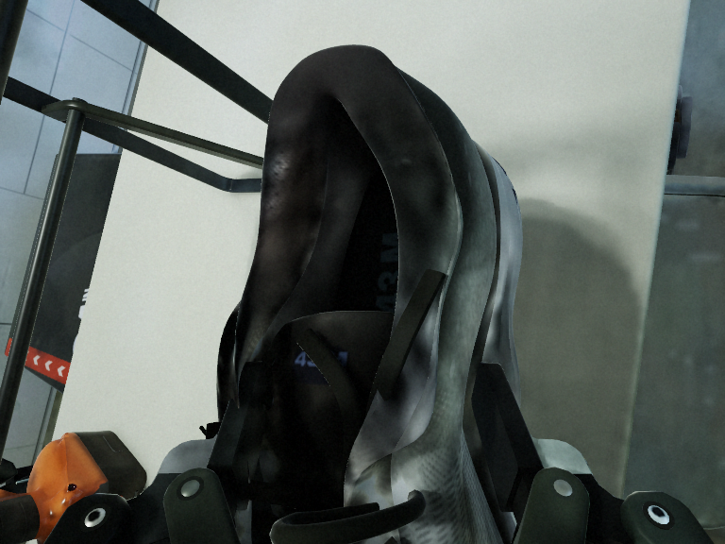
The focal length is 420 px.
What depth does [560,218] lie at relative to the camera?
0.27 m

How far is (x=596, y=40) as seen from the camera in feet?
0.91

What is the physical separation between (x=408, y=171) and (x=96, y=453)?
0.47 m

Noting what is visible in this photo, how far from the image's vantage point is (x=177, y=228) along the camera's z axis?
1.577 ft

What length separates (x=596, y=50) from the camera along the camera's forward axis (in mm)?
277

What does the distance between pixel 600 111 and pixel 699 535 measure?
253 millimetres

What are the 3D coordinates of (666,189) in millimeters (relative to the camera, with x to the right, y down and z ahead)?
(336, -91, 468)

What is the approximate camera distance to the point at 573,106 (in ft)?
0.91

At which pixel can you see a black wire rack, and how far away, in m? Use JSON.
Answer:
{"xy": [73, 116], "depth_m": 0.279}

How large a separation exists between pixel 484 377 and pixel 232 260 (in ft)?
1.12

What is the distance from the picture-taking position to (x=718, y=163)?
936 mm

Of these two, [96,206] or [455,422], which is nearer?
[455,422]

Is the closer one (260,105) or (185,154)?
(260,105)

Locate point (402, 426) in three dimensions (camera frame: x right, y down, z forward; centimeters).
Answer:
(1.0, 3.8, 10.3)

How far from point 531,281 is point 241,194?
0.972ft

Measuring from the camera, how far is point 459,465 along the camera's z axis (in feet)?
0.37

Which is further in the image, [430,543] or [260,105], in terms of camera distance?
[260,105]

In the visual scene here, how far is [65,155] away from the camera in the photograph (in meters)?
0.28
